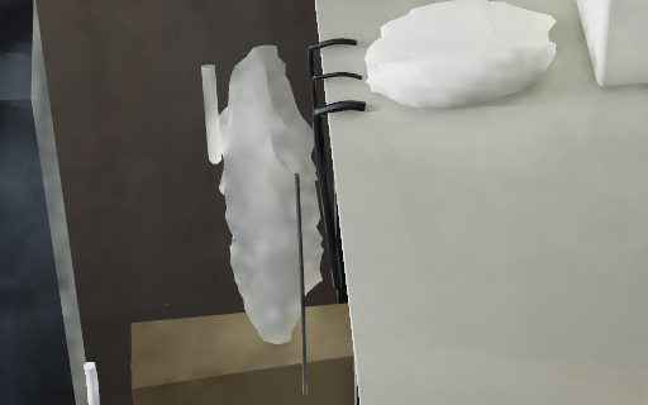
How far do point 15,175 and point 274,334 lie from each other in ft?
1.309

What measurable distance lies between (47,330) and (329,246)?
272mm

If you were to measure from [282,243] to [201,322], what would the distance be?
0.190 meters

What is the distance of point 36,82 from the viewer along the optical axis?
1.841m

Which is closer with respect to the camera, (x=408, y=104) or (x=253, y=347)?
(x=408, y=104)

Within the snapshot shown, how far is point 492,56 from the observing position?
5.694 ft

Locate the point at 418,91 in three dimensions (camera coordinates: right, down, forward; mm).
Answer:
(73, -85, 1743)

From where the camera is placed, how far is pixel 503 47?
5.724ft

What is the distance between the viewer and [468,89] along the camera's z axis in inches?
68.53

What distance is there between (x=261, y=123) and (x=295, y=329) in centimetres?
29.0

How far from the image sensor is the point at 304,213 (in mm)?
2052

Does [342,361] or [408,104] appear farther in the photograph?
[342,361]

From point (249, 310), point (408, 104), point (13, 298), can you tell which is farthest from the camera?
point (249, 310)

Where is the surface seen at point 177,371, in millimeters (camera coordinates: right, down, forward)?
(-139, 161, 2154)

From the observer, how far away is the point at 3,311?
6.385ft

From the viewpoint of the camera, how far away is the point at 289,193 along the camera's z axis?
2.008 meters

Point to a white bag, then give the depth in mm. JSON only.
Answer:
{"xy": [444, 70], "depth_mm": 1730}

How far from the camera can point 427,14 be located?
5.875 feet
